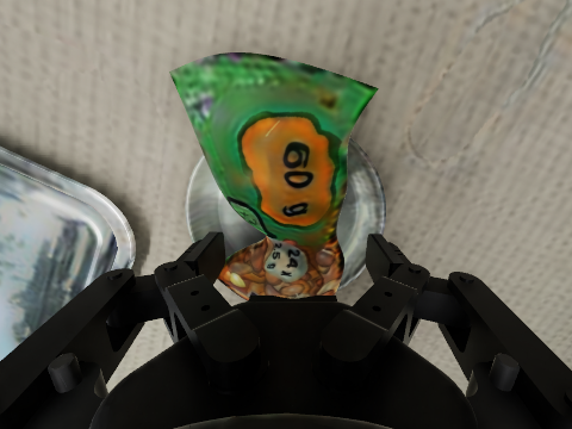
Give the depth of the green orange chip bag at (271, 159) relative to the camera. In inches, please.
5.1 inches
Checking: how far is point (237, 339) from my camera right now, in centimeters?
5.9 centimeters
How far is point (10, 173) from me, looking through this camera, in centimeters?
19.7 centimeters
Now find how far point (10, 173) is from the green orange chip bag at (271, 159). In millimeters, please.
203 millimeters
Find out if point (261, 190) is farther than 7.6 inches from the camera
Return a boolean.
False
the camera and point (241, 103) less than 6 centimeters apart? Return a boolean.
False
